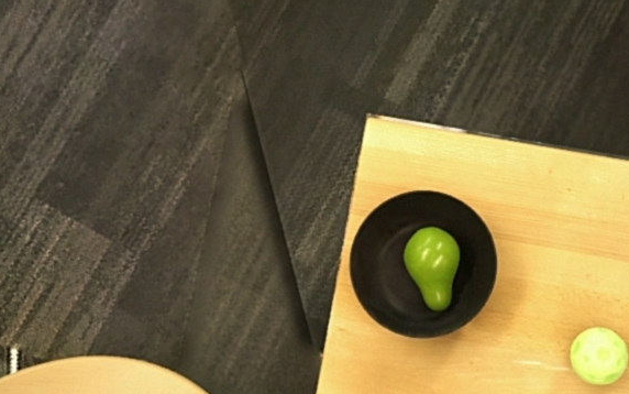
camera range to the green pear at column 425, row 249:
137 cm
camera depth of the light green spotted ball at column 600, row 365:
134 cm
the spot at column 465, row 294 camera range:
142 cm
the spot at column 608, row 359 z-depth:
134 cm
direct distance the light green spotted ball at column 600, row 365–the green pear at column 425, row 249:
24 cm
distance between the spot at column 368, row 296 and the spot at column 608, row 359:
28 cm
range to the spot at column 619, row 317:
142 cm
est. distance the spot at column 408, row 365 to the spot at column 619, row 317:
26 cm
